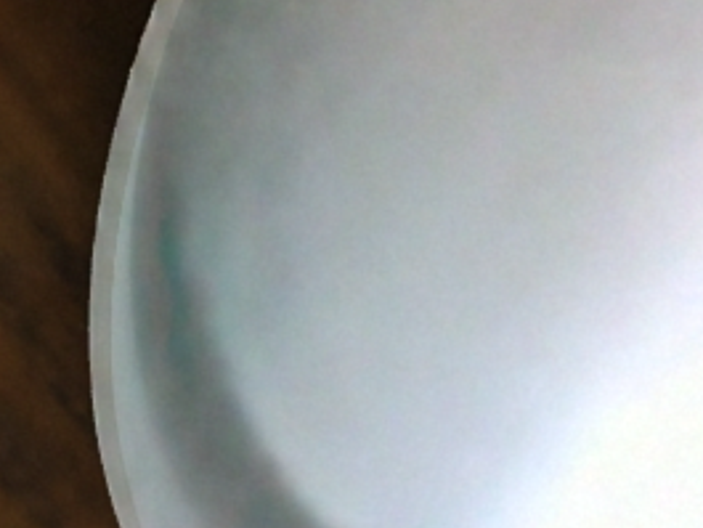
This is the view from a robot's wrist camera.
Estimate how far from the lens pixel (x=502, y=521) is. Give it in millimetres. 196 mm
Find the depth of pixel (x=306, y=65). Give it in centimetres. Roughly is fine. 15 cm
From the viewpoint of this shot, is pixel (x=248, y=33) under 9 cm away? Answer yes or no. no
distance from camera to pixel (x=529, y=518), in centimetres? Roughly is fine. 20 cm
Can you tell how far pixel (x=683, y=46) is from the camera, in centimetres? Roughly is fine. 17 cm
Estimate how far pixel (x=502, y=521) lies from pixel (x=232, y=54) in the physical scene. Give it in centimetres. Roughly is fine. 8 cm
